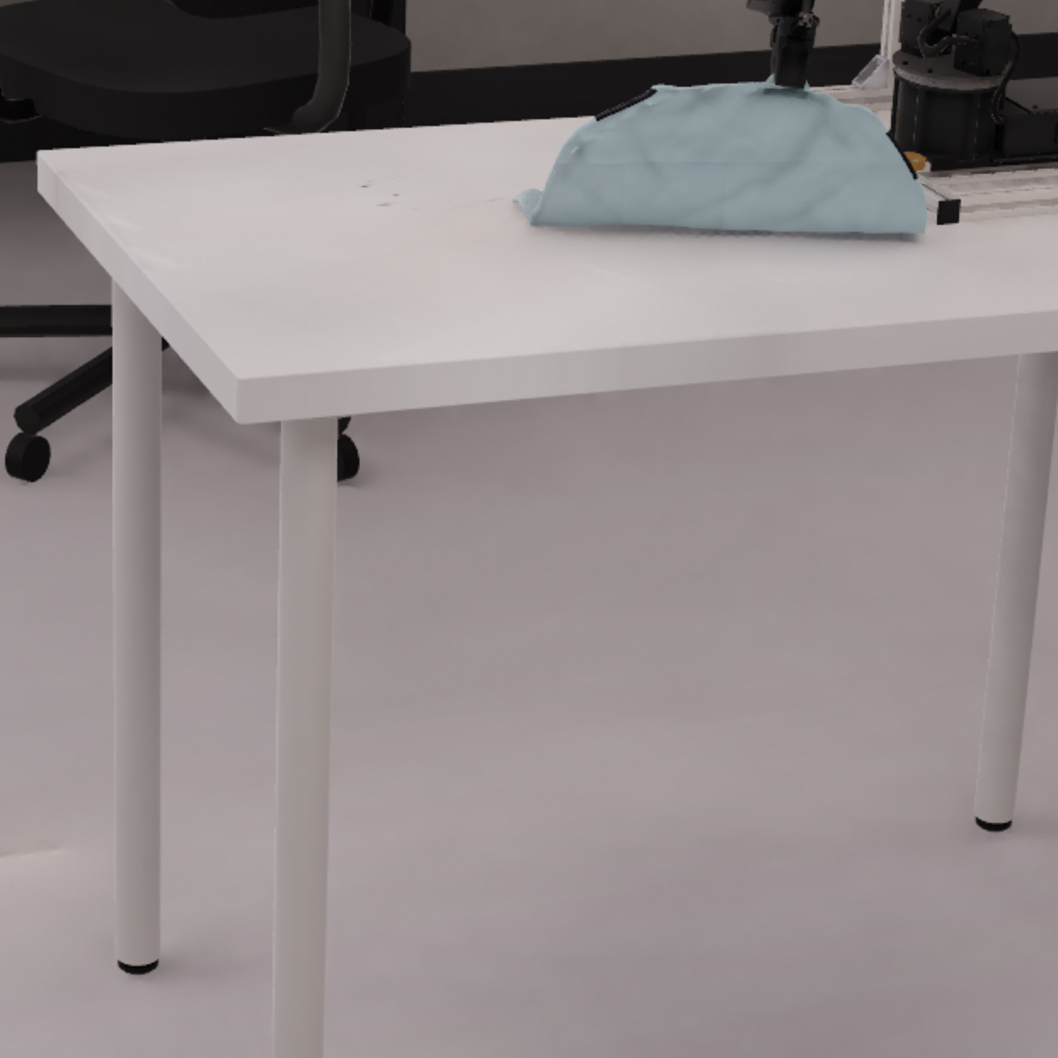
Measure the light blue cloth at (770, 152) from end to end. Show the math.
True span: about 26.7 cm
Endpoints: (560, 149), (905, 155)
Span in pixels = sqrt((905 - 560)^2 + (155 - 149)^2) = 345 px
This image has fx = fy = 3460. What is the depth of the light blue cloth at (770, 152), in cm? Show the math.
Distance from the camera = focal length * true span / span in pixels = 3460 * 26.7 / 345 = 267.8 cm
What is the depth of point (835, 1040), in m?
3.00
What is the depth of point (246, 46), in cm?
413.3
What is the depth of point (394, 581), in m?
3.87
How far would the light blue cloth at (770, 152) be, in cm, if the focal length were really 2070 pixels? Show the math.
Distance from the camera = focal length * true span / span in pixels = 2070 * 26.7 / 345 = 160.2 cm
